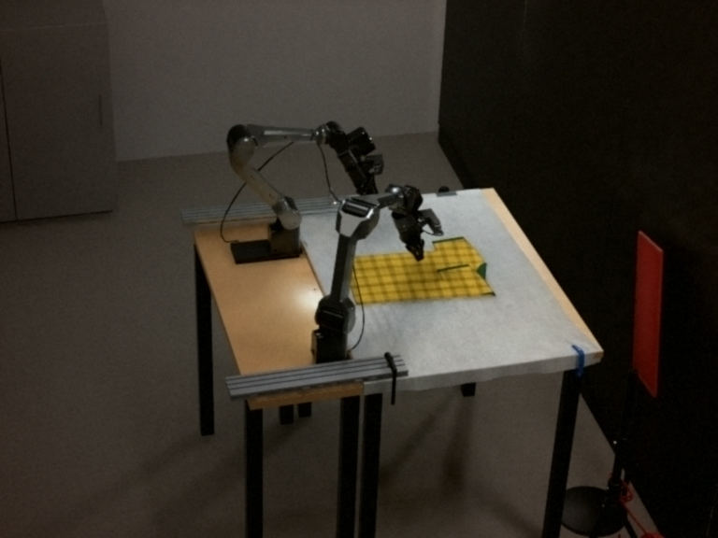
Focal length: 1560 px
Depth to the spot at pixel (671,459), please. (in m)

Around 4.59 m.

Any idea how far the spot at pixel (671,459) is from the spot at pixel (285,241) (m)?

Around 1.31 m.

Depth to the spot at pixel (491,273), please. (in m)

Around 4.54 m.

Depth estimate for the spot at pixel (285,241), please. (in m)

Around 4.56 m.

